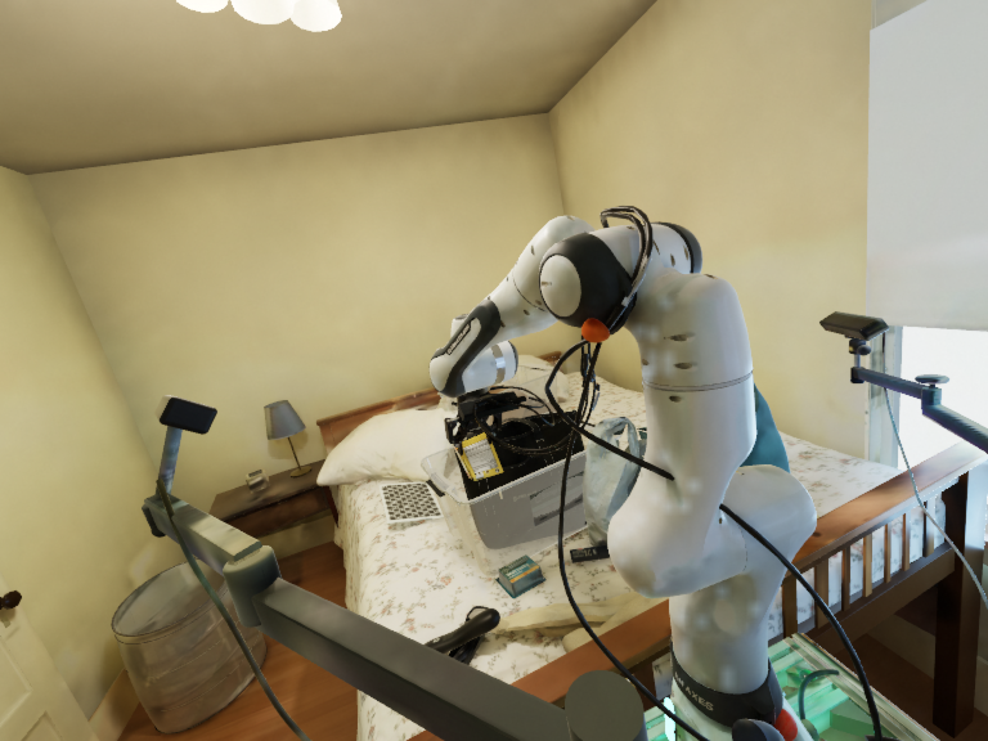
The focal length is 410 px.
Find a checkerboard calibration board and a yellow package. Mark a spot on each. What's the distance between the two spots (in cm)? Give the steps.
Checkerboard calibration board: pixel (413, 506), depth ≈ 150.5 cm
Yellow package: pixel (484, 466), depth ≈ 98.9 cm
Difference across the image ≈ 38.1 cm
Depth difference = 150.5 − 98.9 = 51.6 cm
Straight-line distance = √(difference across the image² + depth difference²) = √(38.1² + 51.6²) = 64.1 cm
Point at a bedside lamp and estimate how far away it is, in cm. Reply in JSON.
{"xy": [281, 418], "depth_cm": 241.3}
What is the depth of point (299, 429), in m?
2.47
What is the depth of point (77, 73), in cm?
140.9
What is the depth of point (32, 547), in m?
1.59
